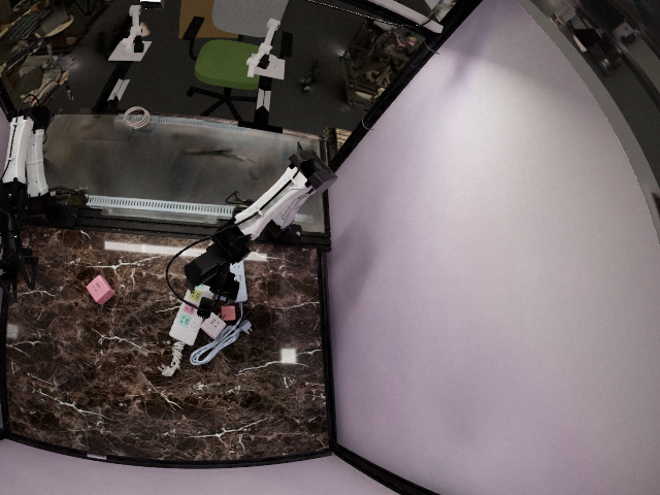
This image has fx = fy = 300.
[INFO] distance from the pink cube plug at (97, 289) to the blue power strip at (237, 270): 0.446 m
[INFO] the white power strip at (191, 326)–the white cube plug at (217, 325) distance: 0.082 m
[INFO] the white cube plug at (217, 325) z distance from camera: 0.792 m
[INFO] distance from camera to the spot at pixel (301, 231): 1.063 m
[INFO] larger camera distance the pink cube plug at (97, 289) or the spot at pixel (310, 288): the spot at pixel (310, 288)
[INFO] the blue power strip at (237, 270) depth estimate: 0.899 m
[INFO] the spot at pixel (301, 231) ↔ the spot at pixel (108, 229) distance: 0.677 m
